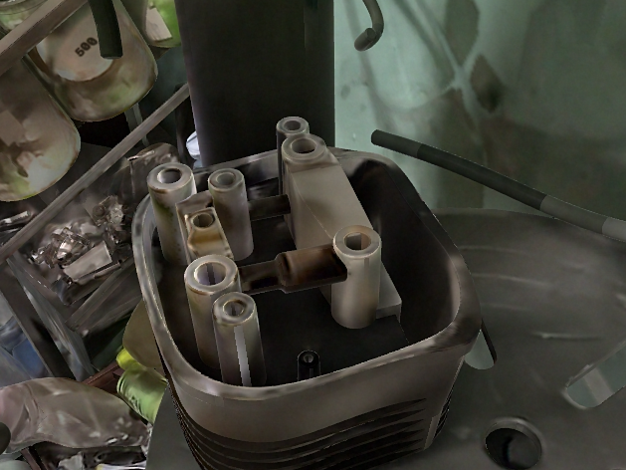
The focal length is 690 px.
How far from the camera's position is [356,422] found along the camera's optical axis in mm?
224

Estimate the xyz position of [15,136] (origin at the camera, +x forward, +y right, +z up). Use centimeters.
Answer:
(69.6, -30.1, 9.9)

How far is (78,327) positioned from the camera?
2.779 feet

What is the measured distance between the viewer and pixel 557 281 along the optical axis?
32.6 centimetres

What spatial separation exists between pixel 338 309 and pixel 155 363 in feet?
2.08

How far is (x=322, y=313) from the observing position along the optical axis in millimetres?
242

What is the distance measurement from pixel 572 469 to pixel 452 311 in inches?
3.17

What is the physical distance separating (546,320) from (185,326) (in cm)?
16.5

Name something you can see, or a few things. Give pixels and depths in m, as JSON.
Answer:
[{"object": "plastic bag", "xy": [48, 405], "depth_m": 0.729}, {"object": "cord", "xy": [363, 44], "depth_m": 0.451}]

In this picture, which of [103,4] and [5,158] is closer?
[103,4]

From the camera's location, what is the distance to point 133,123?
1144mm

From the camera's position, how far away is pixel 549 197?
0.34m

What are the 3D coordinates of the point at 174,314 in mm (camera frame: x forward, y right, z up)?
(243, -49, -28)

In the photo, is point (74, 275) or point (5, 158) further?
point (74, 275)

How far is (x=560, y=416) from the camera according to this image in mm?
271

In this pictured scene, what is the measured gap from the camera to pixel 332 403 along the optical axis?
0.21 m

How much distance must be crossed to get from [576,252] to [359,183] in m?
0.12

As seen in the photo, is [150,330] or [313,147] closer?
[313,147]
